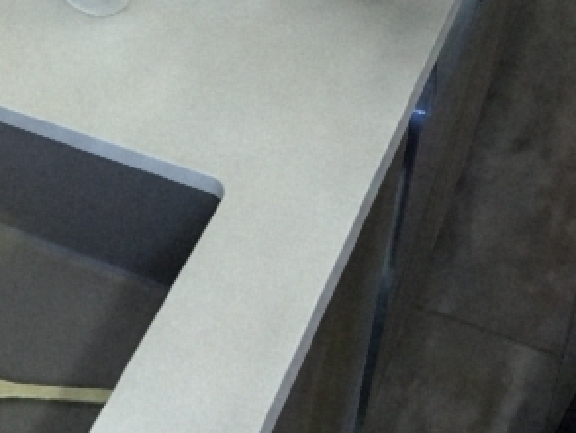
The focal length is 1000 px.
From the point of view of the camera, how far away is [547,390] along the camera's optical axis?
5.183 ft

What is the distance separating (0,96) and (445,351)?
3.427 ft

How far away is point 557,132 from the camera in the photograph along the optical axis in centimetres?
192.3

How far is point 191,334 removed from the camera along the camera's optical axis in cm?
60.9

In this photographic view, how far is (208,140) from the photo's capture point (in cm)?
70.9

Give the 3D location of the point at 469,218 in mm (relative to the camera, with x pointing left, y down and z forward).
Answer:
(-319, 2, 1784)

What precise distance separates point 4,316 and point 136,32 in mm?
253

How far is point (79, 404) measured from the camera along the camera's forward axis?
2.493 feet

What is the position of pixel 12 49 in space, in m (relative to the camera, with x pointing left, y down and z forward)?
(0.215, -0.130, 0.760)

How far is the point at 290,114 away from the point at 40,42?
0.689 feet

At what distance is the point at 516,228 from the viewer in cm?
177.5

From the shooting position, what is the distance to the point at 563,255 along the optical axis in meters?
1.742

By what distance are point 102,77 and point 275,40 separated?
138 millimetres

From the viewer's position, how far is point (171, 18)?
78.9 cm

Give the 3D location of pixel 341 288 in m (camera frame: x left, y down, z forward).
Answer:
(-0.042, 0.056, 0.795)

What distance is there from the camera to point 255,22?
789 mm
